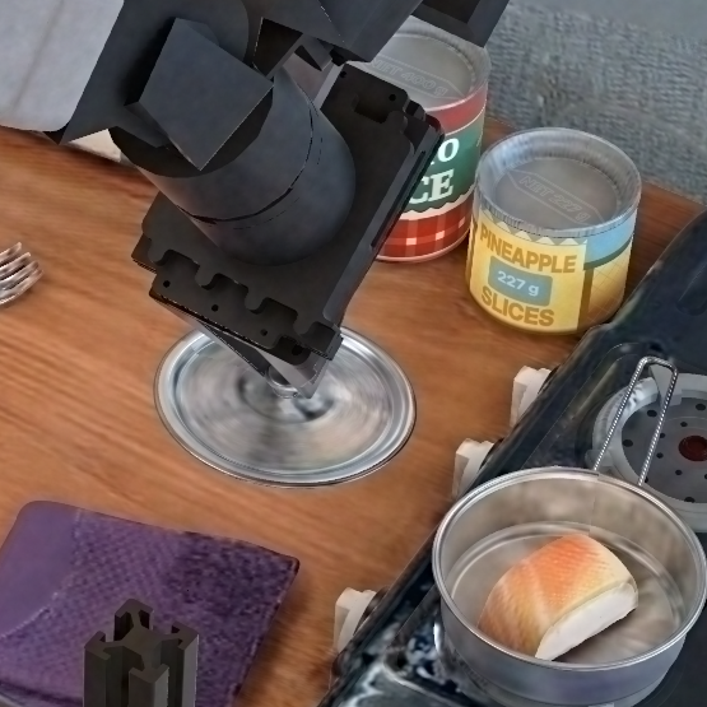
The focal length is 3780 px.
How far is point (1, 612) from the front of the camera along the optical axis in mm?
1393

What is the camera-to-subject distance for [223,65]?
114.5cm

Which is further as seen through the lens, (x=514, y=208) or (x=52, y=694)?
(x=514, y=208)

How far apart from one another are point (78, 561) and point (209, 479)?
7.9 centimetres

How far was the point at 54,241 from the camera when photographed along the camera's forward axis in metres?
1.567

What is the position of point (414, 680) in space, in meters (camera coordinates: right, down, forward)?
(0.022, 0.117, 1.347)

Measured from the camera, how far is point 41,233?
1.570 metres

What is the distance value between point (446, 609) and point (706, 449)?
0.150 metres

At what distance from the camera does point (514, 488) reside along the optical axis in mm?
1371

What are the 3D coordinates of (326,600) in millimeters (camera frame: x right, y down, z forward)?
(-10, 93, 1428)

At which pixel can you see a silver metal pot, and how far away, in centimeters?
(649, 553), 137.7 centimeters

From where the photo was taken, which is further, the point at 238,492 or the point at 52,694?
the point at 238,492

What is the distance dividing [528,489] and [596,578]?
0.184 feet

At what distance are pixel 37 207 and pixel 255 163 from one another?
0.397m

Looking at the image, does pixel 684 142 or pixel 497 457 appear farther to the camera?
pixel 684 142

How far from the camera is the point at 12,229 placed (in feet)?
5.153

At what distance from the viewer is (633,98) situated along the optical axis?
63.30 inches

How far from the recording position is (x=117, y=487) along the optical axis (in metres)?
1.465

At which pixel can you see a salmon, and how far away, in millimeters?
[590, 576], 1332 millimeters
